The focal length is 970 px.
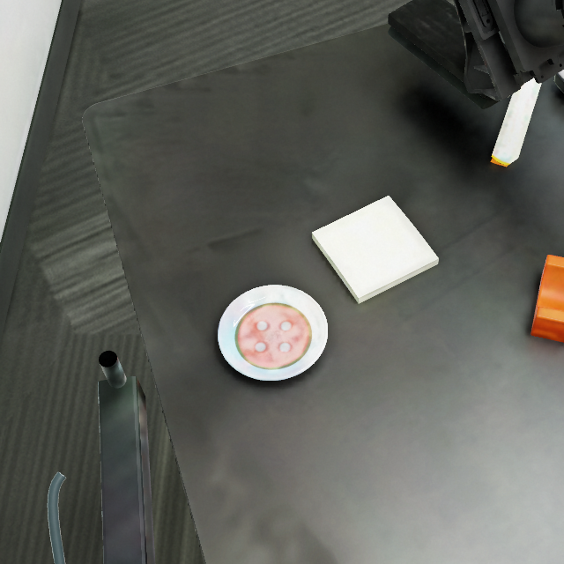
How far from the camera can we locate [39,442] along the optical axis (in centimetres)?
166.1

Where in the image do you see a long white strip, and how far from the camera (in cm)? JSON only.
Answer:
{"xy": [506, 153], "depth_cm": 86.7}

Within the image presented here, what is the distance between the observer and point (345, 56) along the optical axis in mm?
954

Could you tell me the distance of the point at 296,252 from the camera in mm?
828

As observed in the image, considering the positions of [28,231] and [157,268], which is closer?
[157,268]

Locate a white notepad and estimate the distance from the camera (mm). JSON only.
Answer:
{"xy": [368, 241], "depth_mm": 817}

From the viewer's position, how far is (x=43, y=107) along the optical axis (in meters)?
1.999

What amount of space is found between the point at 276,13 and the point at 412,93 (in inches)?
53.71

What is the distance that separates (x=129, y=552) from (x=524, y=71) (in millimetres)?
499

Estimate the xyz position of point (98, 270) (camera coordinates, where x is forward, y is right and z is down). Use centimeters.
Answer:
(185.0, -35.1, -2.3)

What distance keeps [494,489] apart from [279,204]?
1.024 ft

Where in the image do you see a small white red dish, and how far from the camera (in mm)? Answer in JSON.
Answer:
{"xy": [292, 331], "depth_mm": 779}

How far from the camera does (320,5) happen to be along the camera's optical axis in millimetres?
2213

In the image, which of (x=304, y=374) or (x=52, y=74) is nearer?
(x=304, y=374)

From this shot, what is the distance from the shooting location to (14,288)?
183.8cm

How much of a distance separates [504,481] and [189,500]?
23.0cm

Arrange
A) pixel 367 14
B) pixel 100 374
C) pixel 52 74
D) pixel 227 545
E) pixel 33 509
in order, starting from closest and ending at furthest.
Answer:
pixel 227 545
pixel 33 509
pixel 100 374
pixel 52 74
pixel 367 14

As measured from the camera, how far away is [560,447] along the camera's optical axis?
71.5cm

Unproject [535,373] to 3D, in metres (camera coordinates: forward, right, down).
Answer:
(0.749, 0.196, 0.071)

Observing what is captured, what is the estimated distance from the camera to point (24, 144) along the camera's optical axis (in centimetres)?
189.6
